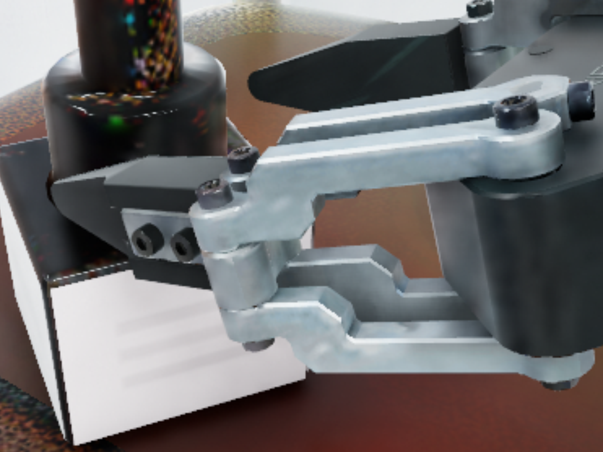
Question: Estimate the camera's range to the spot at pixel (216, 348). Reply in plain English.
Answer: Maybe 0.235 m.

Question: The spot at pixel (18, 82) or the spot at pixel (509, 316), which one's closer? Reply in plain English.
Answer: The nearer one is the spot at pixel (509, 316).

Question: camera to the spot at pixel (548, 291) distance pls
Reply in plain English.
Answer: It's roughly 0.125 m from the lens.

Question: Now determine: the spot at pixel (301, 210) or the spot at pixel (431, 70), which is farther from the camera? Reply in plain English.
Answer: The spot at pixel (431, 70), it's more distant.

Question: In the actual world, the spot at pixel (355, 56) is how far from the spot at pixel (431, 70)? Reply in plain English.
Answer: roughly 0.020 m

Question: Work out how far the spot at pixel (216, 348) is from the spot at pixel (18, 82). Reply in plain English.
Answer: Around 0.547 m.

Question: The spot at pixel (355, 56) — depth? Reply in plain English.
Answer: About 0.225 m from the camera.

